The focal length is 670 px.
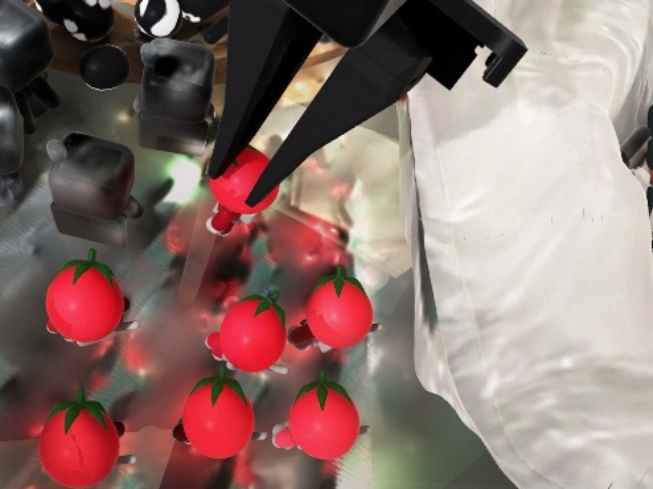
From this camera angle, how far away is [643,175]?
347 millimetres

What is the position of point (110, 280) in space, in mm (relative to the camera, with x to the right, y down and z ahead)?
(-74, 13, 233)

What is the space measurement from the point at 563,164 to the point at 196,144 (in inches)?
6.38

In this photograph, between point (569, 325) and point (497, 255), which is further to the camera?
point (497, 255)

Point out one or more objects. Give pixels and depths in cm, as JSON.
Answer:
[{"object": "tomato-headed figurine", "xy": [69, 460], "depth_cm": 21.1}]

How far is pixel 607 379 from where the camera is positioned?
0.264m

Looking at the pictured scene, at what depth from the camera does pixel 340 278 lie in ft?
0.836

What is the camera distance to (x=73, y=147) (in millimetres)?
236

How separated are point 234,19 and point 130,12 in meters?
0.123

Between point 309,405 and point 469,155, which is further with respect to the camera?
point 469,155

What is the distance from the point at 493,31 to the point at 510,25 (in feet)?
0.607

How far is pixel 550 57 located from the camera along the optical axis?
33.7cm

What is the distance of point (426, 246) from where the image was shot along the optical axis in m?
0.308

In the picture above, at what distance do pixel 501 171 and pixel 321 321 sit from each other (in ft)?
0.402

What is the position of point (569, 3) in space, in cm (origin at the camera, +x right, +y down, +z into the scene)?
(12.8, -12.7, 35.3)

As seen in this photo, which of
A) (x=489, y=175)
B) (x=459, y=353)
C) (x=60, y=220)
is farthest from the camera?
(x=489, y=175)

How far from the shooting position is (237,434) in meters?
0.227

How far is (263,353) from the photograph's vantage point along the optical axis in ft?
0.783
